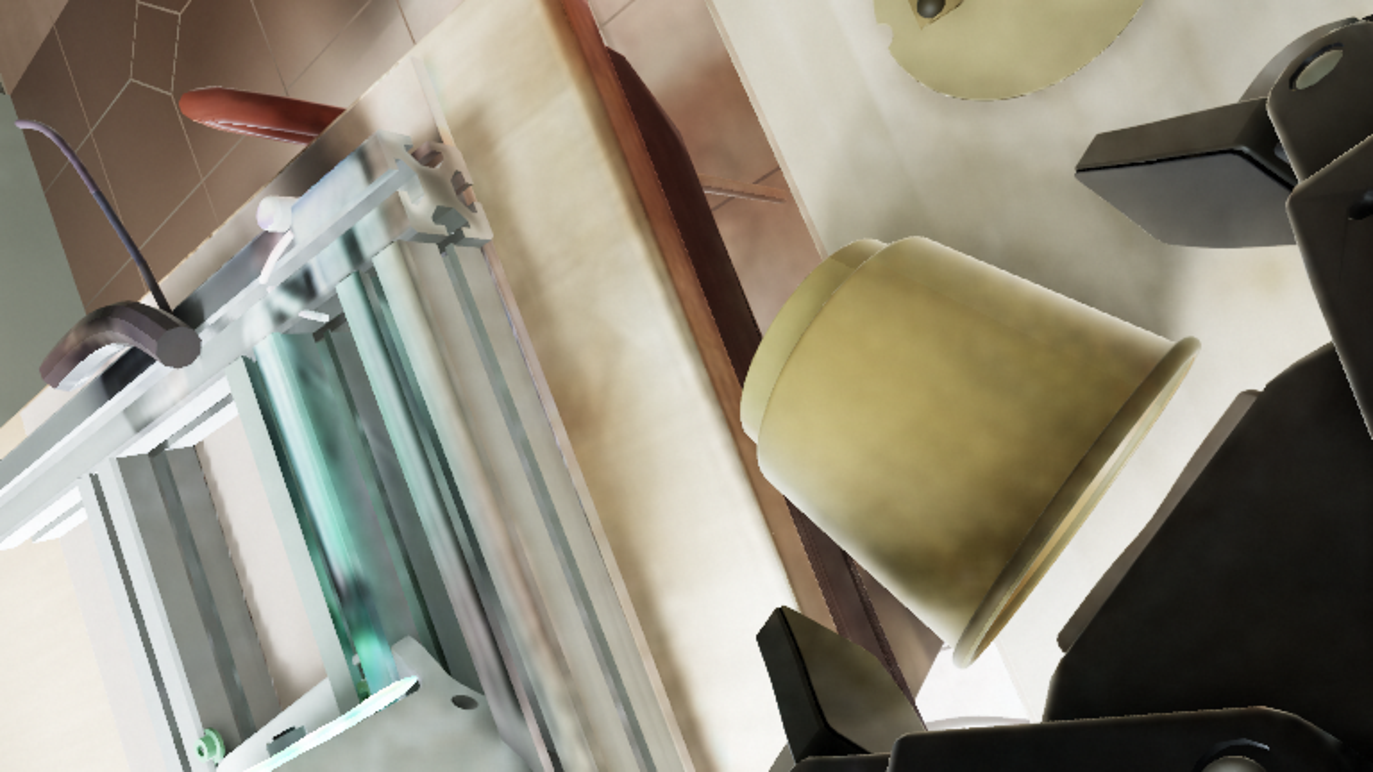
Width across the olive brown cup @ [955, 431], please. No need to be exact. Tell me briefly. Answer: 6 cm, roughly.
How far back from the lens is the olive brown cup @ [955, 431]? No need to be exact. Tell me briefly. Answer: I'd estimate 12 cm.
